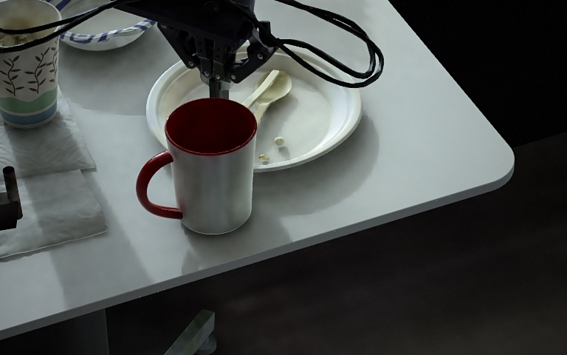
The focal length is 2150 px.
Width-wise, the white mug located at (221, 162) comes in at 0.10m.
